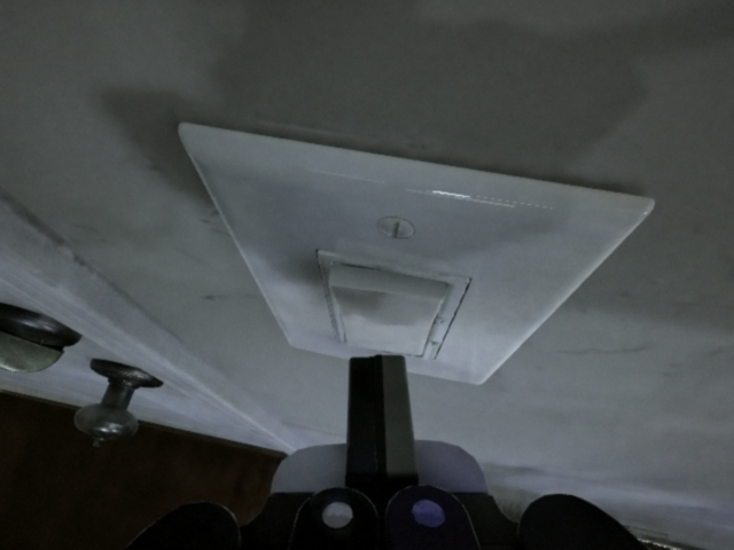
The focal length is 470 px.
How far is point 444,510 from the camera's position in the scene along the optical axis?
0.07 m

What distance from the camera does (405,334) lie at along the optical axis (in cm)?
13.9

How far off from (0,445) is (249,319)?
155.5 cm

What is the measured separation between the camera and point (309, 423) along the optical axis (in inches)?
18.78

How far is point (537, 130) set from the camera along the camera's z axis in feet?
0.23

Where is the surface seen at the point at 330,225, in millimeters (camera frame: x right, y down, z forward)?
(-7, -10, 93)

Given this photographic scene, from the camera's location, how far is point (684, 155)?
0.225 feet

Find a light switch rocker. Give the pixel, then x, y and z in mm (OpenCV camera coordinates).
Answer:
(366, 297), at (0, 5, 109)

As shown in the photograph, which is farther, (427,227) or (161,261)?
(161,261)

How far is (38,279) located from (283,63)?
0.12 metres

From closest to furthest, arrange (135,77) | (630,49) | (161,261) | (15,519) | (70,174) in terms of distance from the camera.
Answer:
(630,49)
(135,77)
(70,174)
(161,261)
(15,519)

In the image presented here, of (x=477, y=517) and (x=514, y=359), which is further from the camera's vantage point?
(x=514, y=359)

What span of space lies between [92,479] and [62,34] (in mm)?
1507

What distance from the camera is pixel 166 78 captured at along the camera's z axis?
0.248 feet

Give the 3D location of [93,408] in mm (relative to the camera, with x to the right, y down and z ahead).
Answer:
(-238, 116, 410)

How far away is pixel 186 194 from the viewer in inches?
4.25

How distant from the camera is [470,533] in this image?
0.216ft

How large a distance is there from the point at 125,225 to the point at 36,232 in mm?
32
